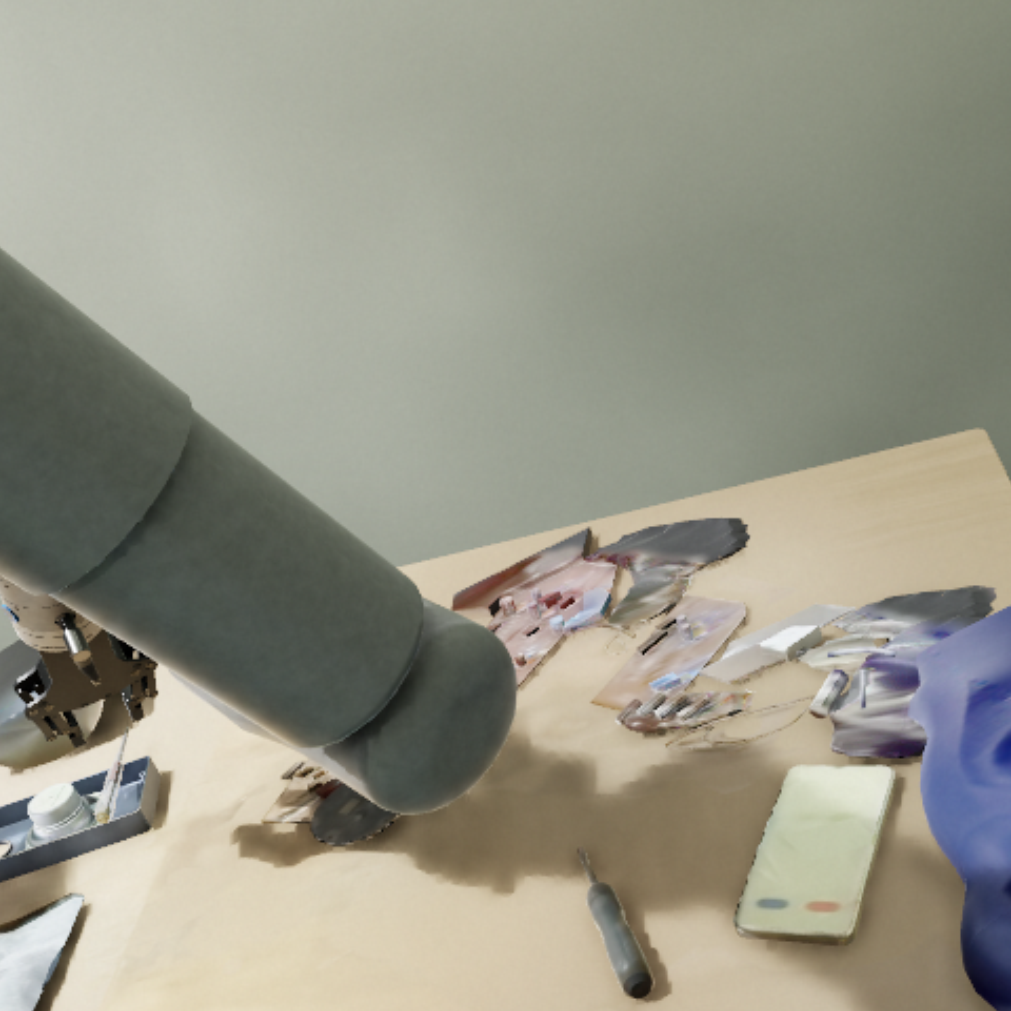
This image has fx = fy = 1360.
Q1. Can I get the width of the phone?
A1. I'd estimate 74 mm.

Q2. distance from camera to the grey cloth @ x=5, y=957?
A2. Around 974 mm.

